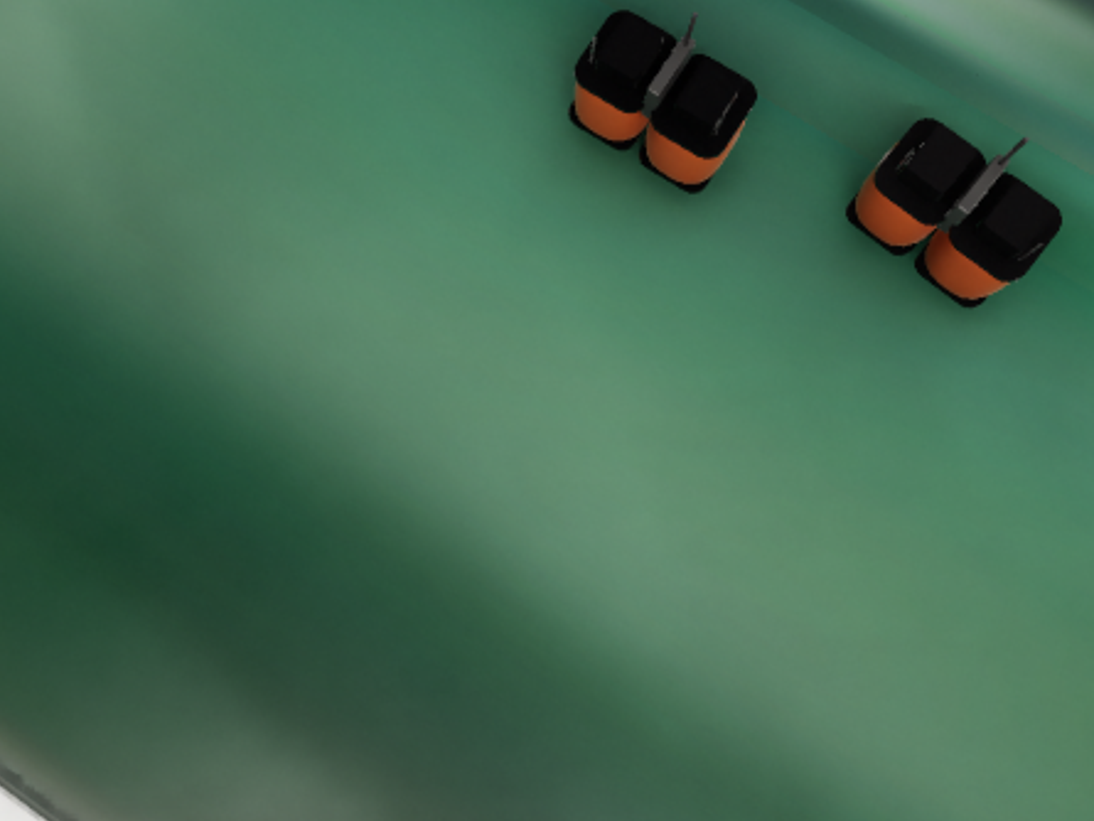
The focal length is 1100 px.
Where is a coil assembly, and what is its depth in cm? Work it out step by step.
Location: (972, 266)
Opposite edges: (892, 145), (1039, 255)
Size in the image = √((1039 − 892)² + (255 − 145)²) = 184 px
Actual size ≈ 5.4 cm
Depth = focal length × actual size / size in the image = 1100 × 5.4 / 184 = 32.3 cm
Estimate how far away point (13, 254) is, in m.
0.360
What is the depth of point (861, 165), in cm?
36.6
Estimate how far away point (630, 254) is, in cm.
35.9
